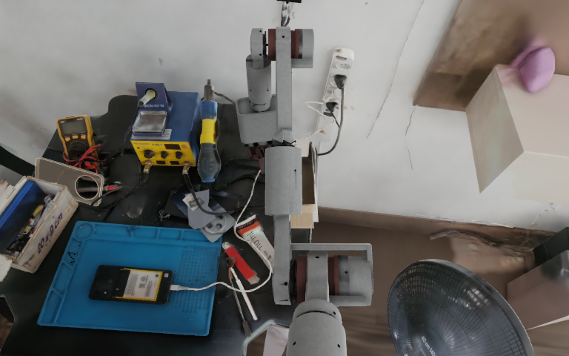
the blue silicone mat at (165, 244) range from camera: 0.902 metres
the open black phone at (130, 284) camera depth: 0.843 metres
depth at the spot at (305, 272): 0.509 metres
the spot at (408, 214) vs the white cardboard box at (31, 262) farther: the spot at (408, 214)
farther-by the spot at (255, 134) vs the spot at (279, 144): 0.169 metres
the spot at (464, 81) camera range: 0.980 metres
